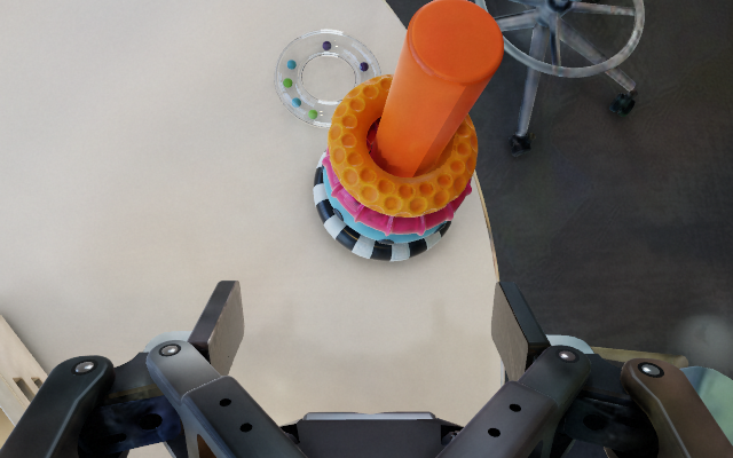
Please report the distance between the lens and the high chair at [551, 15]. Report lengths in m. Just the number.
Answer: 1.462
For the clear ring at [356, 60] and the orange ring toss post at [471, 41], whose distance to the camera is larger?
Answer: clear ring
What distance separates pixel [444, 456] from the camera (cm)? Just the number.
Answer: 9.7
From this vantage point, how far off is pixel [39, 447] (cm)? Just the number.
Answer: 10.3
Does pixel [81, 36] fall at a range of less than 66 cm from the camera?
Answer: yep
